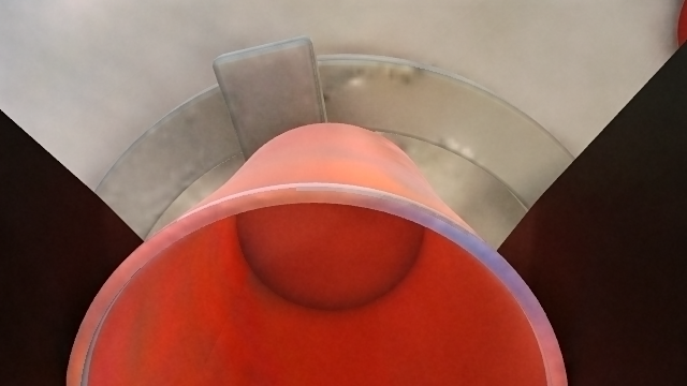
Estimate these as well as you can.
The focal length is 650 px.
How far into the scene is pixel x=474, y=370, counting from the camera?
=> Roughly 0.074 m
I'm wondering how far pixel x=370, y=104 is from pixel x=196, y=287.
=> Roughly 0.061 m
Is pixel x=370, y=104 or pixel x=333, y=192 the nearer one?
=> Pixel x=333, y=192
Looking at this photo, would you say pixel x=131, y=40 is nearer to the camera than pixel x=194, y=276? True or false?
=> False
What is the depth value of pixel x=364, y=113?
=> Roughly 0.131 m
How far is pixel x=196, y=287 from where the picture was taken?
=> Roughly 0.084 m
